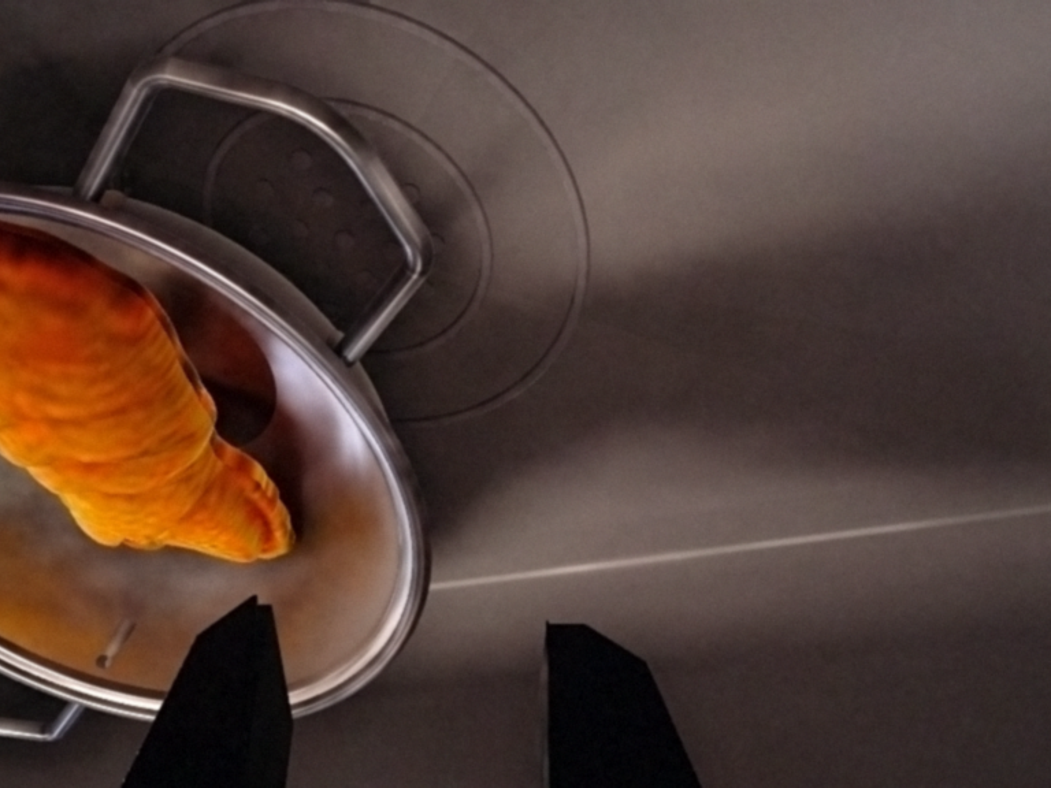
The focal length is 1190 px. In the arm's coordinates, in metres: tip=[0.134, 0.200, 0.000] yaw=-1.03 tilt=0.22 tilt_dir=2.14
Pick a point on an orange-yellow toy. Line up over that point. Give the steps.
Orange-yellow toy: pixel (8, 357)
Where the gripper would land: (504, 394)
Error right in the image ≈ -0.050 m
Error up in the image ≈ 0.026 m
Image right, in the arm's axes = (cos(yaw), sin(yaw)) = (cos(-1.03), sin(-1.03)) = (0.515, -0.857)
Image up, in the arm's axes = (-sin(yaw), cos(yaw)) = (0.857, 0.515)
Move = error right · image right + error up · image up = -0.050 · (0.515, -0.857) + 0.026 · (0.857, 0.515) = (-0.003, 0.056) m
Goal = tip + move = (0.134, 0.200) + (-0.003, 0.056) = (0.131, 0.256) m
Length of the move = √((-0.003)² + 0.056²) = 0.056 m
Lined up to begin with (within 0.02 m)? 0.056 ≥ 0.02, so no
